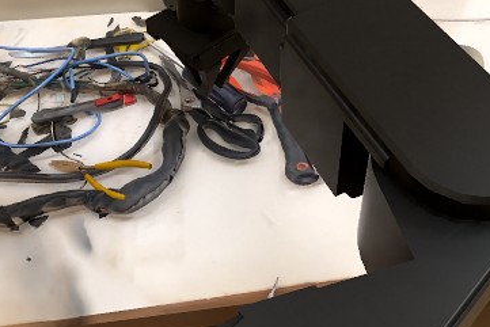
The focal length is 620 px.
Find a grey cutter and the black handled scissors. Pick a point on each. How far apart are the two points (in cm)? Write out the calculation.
Grey cutter: at (45, 117), depth ~ 78.3 cm
Black handled scissors: at (192, 99), depth ~ 81.5 cm
Gap across the image ~ 18.0 cm
Depth gap = 81.5 - 78.3 = 3.2 cm
Distance = sqrt(gap across the image**2 + depth gap**2) = sqrt(18.0**2 + 3.2**2) = 18.3 cm
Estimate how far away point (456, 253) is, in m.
0.291
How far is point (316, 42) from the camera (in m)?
0.357
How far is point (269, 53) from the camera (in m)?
0.453
